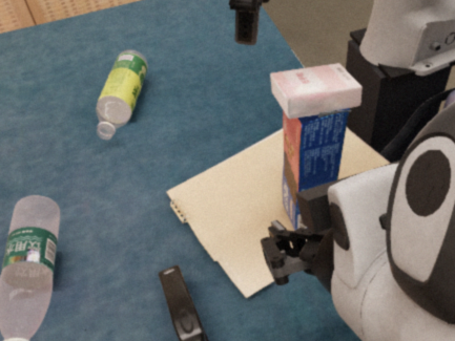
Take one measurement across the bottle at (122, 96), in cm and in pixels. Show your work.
Real size ≈ 6.1 cm
Opposite edges: (103, 88), (136, 102)
Size in the image = sqrt((136 - 103)^2 + (102 - 88)^2) = 36 px
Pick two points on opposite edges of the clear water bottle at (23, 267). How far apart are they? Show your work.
Real size ≈ 6.3 cm
Opposite edges: (2, 263), (53, 273)
Size in the image = sqrt((53 - 2)^2 + (273 - 263)^2) = 52 px
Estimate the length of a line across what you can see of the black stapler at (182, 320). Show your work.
Real size ≈ 2.9 cm
Opposite edges: (172, 324), (198, 314)
Size in the image = sqrt((198 - 172)^2 + (324 - 314)^2) = 28 px
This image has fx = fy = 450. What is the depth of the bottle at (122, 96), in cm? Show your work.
Depth = focal length * real size / size in the image = 450 * 6.1 / 36 = 76.2 cm
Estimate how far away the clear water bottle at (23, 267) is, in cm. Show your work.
Depth = focal length * real size / size in the image = 450 * 6.3 / 52 = 54.5 cm
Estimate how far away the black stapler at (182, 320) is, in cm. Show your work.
Depth = focal length * real size / size in the image = 450 * 2.9 / 28 = 46.6 cm
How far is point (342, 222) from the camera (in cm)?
29.4
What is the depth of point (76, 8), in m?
1.245
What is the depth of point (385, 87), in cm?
82.1
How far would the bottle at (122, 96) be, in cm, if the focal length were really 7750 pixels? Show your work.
Depth = focal length * real size / size in the image = 7750 * 6.1 / 36 = 1313.2 cm
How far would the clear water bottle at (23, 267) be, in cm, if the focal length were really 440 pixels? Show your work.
Depth = focal length * real size / size in the image = 440 * 6.3 / 52 = 53.3 cm
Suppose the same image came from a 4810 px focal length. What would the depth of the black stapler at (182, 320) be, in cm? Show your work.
Depth = focal length * real size / size in the image = 4810 * 2.9 / 28 = 498.2 cm
